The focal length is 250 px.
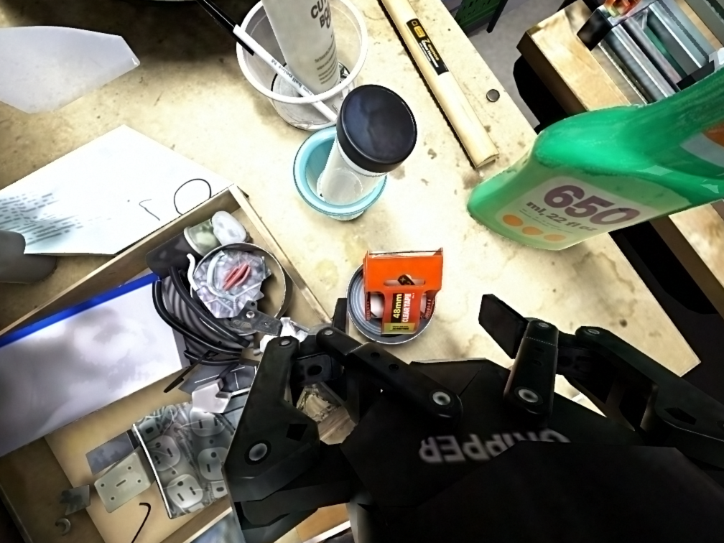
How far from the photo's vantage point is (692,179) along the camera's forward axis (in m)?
0.14

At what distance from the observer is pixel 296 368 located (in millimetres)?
106

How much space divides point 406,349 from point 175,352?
21.4 centimetres

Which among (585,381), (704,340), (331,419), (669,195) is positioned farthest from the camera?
(704,340)

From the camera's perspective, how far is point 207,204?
0.24 m

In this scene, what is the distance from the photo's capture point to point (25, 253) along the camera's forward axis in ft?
0.78

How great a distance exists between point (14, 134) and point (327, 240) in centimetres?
36.8

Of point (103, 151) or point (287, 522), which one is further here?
point (103, 151)

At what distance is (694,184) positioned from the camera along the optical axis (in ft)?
0.46

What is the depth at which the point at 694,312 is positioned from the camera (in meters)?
1.20

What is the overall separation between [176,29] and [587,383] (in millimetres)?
501

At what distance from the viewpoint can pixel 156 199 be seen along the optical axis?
0.24 metres

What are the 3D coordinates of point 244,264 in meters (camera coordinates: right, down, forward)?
(-0.109, -0.007, 0.234)

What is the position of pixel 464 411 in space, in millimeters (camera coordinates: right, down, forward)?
(31, 42, 75)

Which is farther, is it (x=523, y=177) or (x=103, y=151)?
(x=103, y=151)

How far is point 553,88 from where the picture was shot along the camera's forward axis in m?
0.45

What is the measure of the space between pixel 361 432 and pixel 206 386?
0.660 ft
